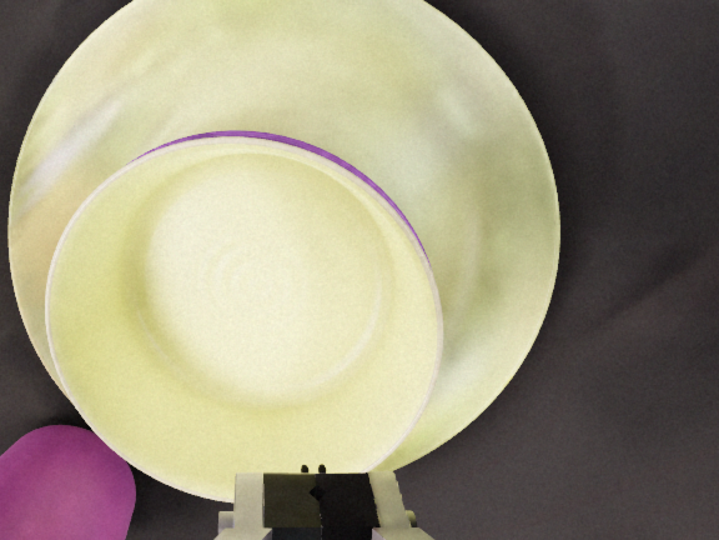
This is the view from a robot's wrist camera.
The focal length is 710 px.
Measured against the claw, the yellow bowl seen at (219, 351) lies left.
The sideways and vertical offset from the gripper's axis to point (663, 16) is 12 cm right and 9 cm up.
Measured sideways from the fingers, the position of point (105, 120) is 6 cm left.
The approach-axis offset between the TCP and the yellow bowl seen at (219, 351) is 12 cm.
The range from the camera to point (663, 16) is 22 cm.
The forward offset of point (105, 120) from the gripper's fingertips along the gripper's pointing direction is 14 cm.
